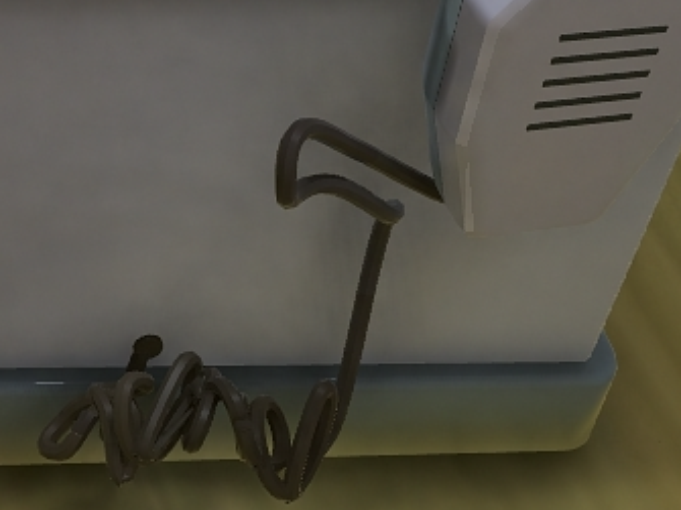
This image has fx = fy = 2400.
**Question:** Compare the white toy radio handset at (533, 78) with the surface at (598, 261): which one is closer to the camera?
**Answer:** the white toy radio handset at (533, 78)

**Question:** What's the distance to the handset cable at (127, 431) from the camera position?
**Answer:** about 15 inches

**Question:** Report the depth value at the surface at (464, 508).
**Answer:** about 17 inches

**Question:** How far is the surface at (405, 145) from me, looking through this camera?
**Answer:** about 15 inches

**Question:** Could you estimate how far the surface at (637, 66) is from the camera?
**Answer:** about 14 inches

